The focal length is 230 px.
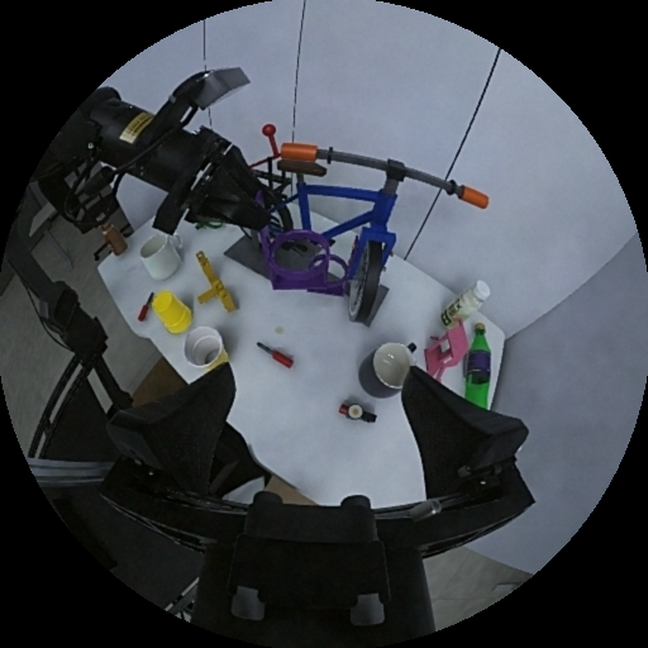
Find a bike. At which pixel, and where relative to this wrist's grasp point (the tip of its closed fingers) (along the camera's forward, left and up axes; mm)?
(372, 299), offset (221, -77, 69)

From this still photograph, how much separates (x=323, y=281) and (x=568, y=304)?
57.2 cm

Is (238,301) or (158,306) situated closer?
(158,306)

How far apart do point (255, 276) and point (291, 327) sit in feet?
0.526

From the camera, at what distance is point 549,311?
36.8 cm

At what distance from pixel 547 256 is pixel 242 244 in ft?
2.431

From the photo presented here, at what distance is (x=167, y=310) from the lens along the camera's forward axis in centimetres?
36.0

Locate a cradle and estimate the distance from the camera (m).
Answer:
[456,348], 0.363 m

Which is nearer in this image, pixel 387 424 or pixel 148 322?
pixel 387 424

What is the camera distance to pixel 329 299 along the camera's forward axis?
1.636 feet

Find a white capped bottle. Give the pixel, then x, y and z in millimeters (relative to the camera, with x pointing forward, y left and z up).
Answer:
[471, 299], at (398, -306, 51)

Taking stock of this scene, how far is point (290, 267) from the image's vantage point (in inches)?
20.40

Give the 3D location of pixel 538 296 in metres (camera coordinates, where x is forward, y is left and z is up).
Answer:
(0.376, -0.531, 0.067)

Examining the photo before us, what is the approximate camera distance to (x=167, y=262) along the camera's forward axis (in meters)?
0.447

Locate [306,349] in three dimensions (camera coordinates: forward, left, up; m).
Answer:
(0.439, 0.033, -0.051)

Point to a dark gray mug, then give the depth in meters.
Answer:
(376, 382), 0.345 meters

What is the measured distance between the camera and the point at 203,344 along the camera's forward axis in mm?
380

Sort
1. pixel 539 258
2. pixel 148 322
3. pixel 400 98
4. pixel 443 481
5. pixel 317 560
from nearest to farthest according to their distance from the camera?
pixel 317 560
pixel 443 481
pixel 400 98
pixel 539 258
pixel 148 322

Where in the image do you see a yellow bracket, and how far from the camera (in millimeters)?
(209,275), 457 millimeters

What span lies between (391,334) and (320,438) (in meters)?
0.260

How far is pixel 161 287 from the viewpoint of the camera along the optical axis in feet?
1.532

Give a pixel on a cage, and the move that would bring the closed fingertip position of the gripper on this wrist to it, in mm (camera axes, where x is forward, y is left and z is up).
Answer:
(286, 281), offset (191, 50, 90)

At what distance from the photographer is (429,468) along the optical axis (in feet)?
0.253
